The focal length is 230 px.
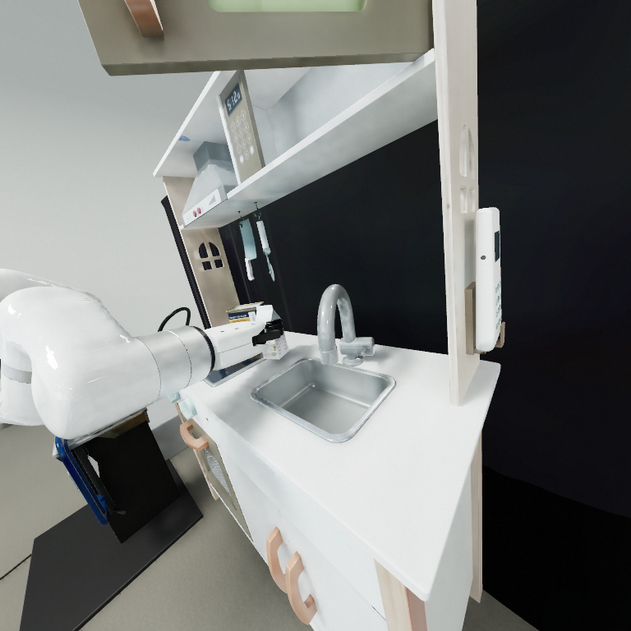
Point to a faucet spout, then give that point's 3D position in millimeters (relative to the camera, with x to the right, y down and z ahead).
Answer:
[324,315], at (11, 0, 279)

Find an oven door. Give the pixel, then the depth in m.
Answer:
(224, 490), 0.611 m

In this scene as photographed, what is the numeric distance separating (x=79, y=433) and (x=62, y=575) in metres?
0.85

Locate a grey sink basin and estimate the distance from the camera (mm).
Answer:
(298,398), 421 mm

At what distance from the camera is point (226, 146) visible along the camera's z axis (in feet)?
1.68

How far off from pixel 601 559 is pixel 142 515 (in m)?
1.10

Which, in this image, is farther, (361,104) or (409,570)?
(361,104)

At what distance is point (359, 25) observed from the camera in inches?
6.66

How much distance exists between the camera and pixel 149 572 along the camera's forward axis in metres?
0.59

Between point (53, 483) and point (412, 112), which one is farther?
point (53, 483)

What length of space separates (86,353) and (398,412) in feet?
1.02

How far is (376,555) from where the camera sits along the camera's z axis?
0.15m

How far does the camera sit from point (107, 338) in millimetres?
217

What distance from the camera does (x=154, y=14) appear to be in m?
0.13

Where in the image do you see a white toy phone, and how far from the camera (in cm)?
(487, 217), 21.5 cm

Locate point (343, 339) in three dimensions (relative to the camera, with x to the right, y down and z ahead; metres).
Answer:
(0.047, 0.041, 0.396)

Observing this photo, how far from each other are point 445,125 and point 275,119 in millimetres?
349

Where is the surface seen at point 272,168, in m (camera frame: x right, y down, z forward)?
(-0.062, -0.210, 0.332)

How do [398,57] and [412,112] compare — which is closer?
[398,57]

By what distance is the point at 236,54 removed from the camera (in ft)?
0.51

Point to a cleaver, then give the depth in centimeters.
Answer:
(246, 235), 55.0 centimeters

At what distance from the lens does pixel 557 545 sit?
1.608 feet
